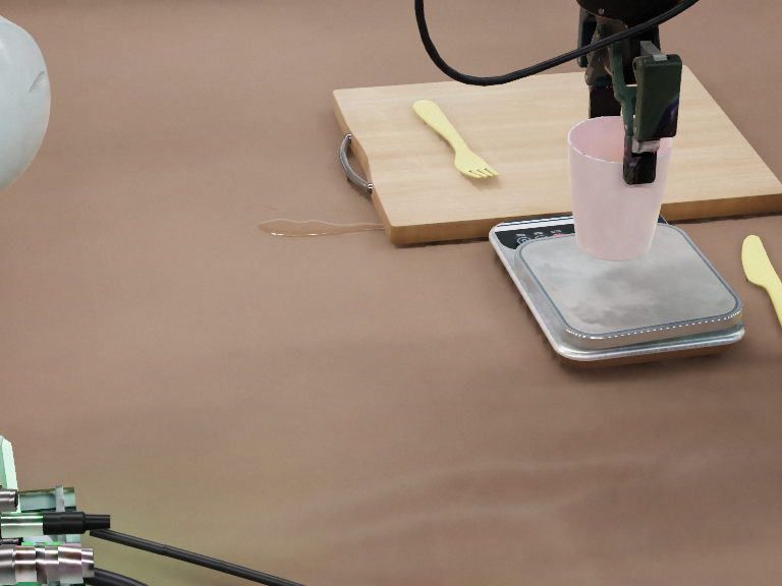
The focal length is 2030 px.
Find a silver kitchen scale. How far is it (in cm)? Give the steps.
Position in the image: (678, 278)
Endpoints: (523, 297), (721, 275)
Size in pixels = sqrt((721 - 523)^2 + (297 - 275)^2) = 199 px
Real size ≈ 14.9 cm
Distance = focal length * real size / size in pixels = 2030 * 14.9 / 199 = 152.0 cm
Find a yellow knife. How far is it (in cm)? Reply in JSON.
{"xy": [752, 264], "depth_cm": 158.9}
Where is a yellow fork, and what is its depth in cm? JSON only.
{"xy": [430, 109], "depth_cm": 177.0}
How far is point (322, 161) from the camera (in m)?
1.734
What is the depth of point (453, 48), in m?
1.942
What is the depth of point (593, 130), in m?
1.478
